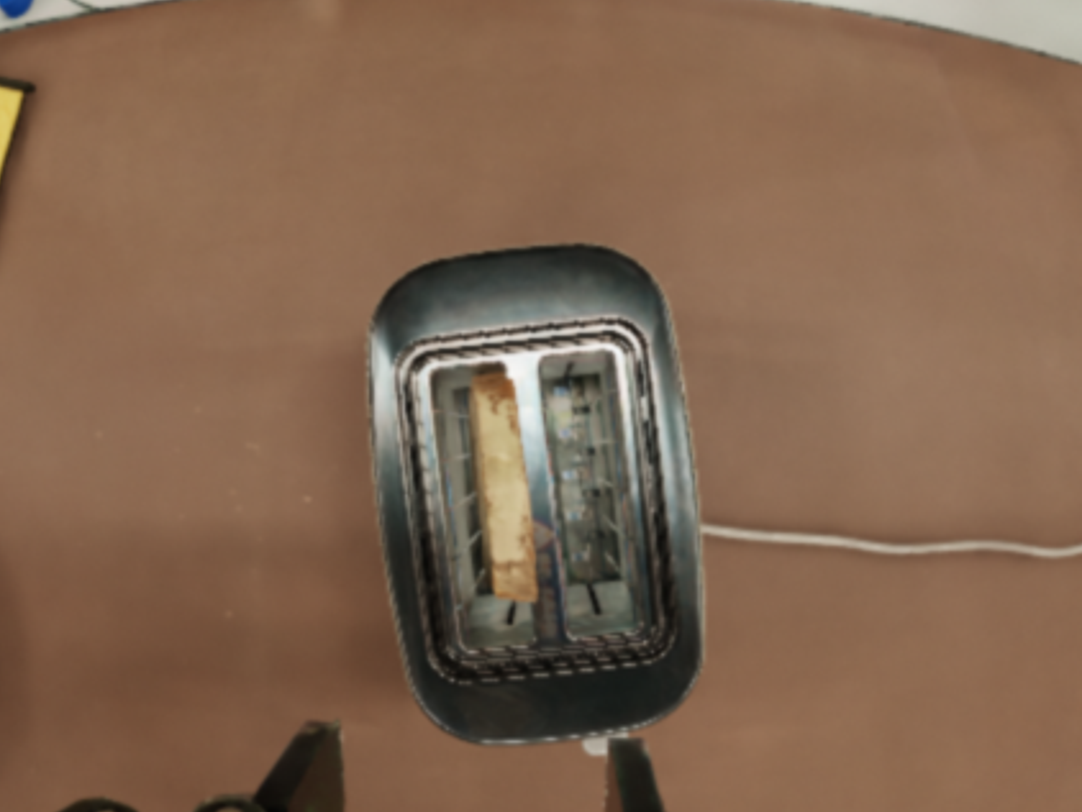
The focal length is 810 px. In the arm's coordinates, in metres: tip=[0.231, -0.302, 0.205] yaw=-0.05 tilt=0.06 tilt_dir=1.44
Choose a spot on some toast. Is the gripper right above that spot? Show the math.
Toast: at (488, 470)
Where the gripper would land: (512, 590)
Gap right in the image ≈ -0.010 m
Gap up in the image ≈ 0.056 m
Image right, in the arm's axes = (cos(yaw), sin(yaw)) = (cos(-0.05), sin(-0.05)) = (0.999, -0.050)
Image up, in the arm's axes = (-sin(yaw), cos(yaw)) = (0.050, 0.999)
Move = gap right · image right + gap up · image up = -0.010 · (0.999, -0.050) + 0.056 · (0.050, 0.999) = (-0.007, 0.056) m
New position = tip + move = (0.231, -0.302) + (-0.007, 0.056) = (0.224, -0.246) m
Distance to move = √((-0.007)² + 0.056²) = 0.056 m
Lined up (within 0.02 m)? 0.056 ≥ 0.02, so no
